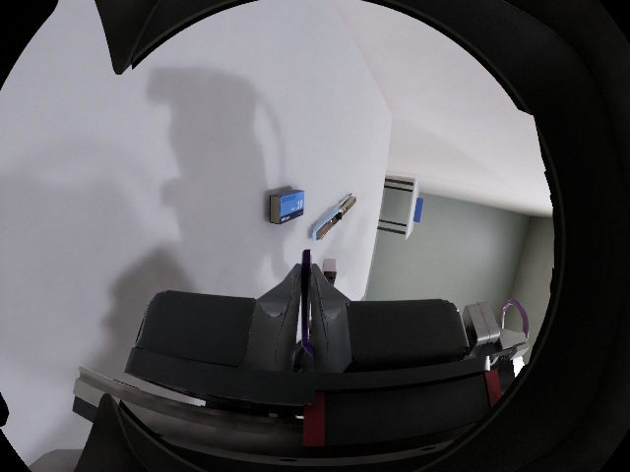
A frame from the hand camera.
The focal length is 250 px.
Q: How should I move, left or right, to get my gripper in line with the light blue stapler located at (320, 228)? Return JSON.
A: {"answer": "right"}
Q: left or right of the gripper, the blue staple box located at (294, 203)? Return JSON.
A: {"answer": "left"}
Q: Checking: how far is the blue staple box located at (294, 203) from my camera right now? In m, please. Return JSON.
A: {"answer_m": 0.271}
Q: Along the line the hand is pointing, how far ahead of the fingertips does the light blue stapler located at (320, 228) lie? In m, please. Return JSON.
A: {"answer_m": 0.158}
